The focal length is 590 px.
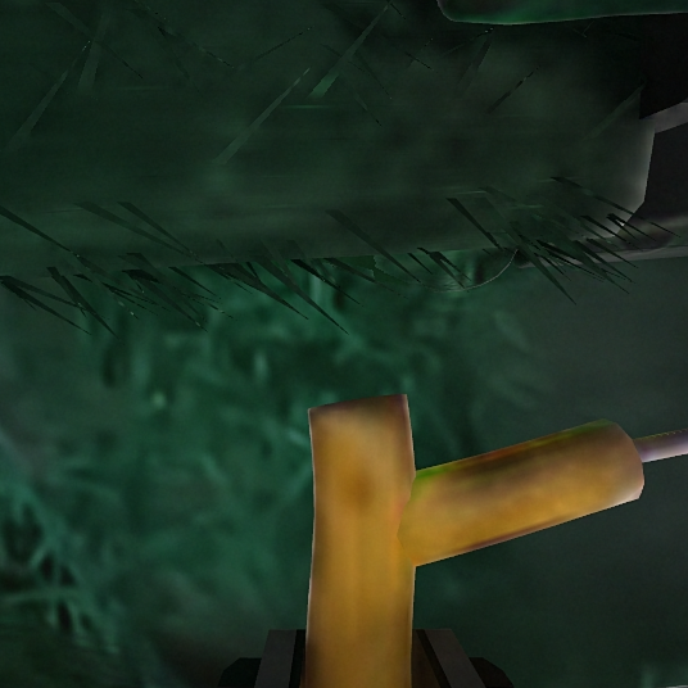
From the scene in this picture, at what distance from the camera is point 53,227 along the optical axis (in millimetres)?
90

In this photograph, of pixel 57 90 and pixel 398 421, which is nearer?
pixel 57 90

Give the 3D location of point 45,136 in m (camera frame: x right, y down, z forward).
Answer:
(-0.044, -0.031, 0.085)

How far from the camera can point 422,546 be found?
0.342 feet

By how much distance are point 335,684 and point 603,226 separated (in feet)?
0.301

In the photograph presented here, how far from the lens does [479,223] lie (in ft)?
0.343

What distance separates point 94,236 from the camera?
9.2 centimetres

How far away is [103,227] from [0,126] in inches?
0.78

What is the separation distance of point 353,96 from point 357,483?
2.48 inches

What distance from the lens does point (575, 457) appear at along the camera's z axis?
112 mm

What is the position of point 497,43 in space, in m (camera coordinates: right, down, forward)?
(0.024, -0.048, 0.094)

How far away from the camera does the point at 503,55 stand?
0.311 feet

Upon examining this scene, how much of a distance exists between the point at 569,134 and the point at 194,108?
2.41 inches

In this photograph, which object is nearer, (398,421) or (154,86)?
(154,86)

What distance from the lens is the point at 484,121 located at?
96 mm

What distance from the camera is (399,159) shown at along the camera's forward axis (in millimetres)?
96

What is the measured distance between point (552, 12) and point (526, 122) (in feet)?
0.076

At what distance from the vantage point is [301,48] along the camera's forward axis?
8.9 cm

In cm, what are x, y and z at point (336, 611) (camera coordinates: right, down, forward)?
(-0.1, 4.5, 10.0)
